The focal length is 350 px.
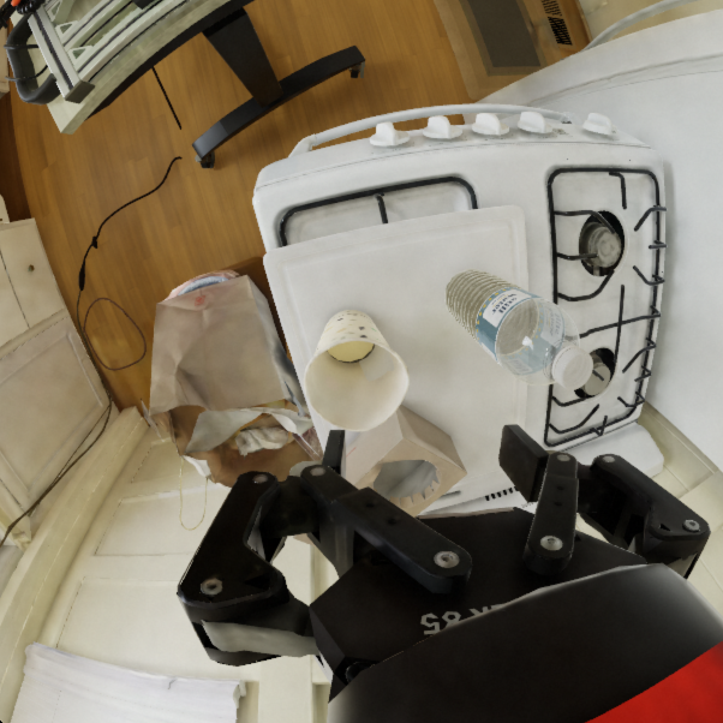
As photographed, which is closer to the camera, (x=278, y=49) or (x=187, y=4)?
(x=187, y=4)

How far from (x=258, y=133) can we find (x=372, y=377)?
1149 millimetres

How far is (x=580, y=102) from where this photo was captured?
495 millimetres

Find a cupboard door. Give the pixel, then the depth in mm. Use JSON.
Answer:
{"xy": [47, 417], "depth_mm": 994}

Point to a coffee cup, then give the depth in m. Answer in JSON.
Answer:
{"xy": [348, 394], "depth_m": 0.350}

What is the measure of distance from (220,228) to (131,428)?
0.997 m

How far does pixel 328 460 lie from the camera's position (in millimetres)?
126

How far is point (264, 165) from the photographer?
1107mm

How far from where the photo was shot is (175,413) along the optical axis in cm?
61.7

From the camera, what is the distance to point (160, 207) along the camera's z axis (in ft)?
3.678

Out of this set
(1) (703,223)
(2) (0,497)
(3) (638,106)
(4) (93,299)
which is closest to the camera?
(1) (703,223)

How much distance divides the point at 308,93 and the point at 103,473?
165.1cm

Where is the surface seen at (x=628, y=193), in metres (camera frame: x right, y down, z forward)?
(0.408, -0.255, 0.390)

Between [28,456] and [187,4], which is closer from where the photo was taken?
[187,4]

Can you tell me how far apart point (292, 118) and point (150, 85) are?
616mm

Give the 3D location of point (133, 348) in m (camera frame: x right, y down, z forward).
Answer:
(-1.011, -0.054, 1.351)

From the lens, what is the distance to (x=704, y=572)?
0.302m

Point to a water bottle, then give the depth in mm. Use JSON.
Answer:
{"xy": [517, 322], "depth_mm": 230}

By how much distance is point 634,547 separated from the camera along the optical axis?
70mm

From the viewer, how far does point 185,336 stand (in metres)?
0.576
